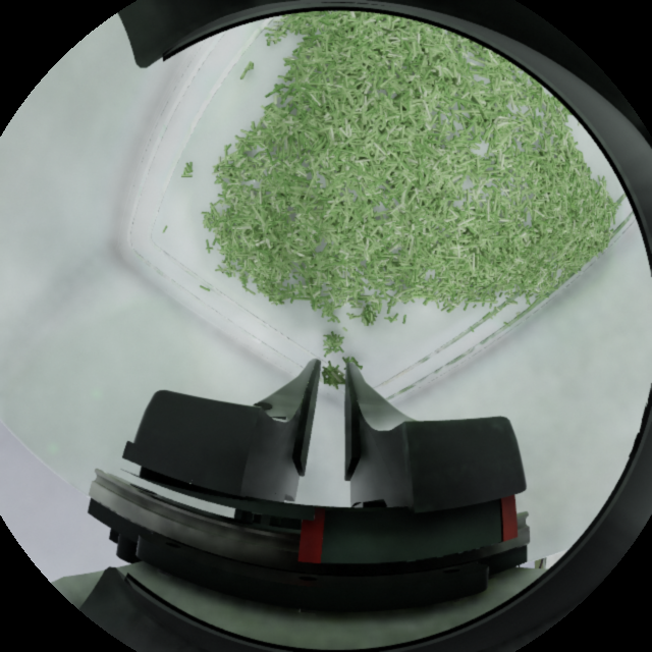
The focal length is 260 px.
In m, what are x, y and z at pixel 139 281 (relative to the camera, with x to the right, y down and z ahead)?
(-0.139, -0.033, 0.157)

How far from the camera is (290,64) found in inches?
2.88

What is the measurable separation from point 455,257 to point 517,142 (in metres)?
0.073

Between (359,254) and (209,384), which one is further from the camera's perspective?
(209,384)

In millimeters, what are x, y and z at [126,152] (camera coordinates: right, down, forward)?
(-113, -99, 93)

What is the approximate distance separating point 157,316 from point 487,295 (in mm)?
218

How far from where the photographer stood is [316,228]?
124 mm

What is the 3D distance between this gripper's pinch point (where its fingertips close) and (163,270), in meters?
0.130

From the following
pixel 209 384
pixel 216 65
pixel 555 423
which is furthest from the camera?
pixel 209 384

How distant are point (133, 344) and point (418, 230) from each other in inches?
7.16

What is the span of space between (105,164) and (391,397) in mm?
259

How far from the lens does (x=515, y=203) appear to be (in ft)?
0.326

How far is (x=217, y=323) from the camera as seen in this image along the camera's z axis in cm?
17.9

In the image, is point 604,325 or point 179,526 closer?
point 179,526

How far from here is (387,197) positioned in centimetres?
11.1

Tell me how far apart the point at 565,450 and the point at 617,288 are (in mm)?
106

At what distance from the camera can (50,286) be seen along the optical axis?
0.094 metres

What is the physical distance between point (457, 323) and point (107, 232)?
247mm

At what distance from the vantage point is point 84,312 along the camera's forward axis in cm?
11.9

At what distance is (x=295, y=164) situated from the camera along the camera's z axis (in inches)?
4.13

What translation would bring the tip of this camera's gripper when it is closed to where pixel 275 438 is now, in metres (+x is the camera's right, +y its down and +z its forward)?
(-0.014, 0.005, -0.097)

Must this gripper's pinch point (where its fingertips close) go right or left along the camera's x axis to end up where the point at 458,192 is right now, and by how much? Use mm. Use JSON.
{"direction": "right", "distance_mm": 61}

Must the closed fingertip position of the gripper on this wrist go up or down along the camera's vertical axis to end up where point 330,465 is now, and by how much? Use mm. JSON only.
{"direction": "down", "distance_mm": 92}

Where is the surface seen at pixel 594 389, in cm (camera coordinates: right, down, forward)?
(15.0, 3.6, 8.6)

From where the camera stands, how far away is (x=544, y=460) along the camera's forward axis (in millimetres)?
94

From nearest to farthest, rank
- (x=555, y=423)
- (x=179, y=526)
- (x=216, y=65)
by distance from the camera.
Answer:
(x=179, y=526) → (x=216, y=65) → (x=555, y=423)

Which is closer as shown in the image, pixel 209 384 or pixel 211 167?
pixel 211 167
